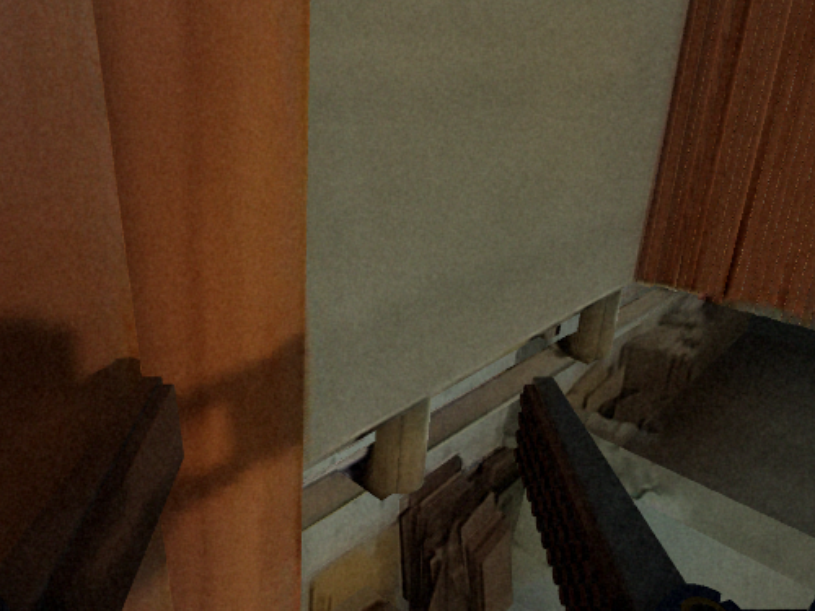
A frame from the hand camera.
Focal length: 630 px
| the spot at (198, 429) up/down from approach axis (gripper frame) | Down 3.1 cm |
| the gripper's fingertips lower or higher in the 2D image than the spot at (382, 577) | Higher |
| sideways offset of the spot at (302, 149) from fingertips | Left 1.5 cm |
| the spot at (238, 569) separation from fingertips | 10.6 cm |
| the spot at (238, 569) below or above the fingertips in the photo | Below |
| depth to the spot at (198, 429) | 18.6 cm |
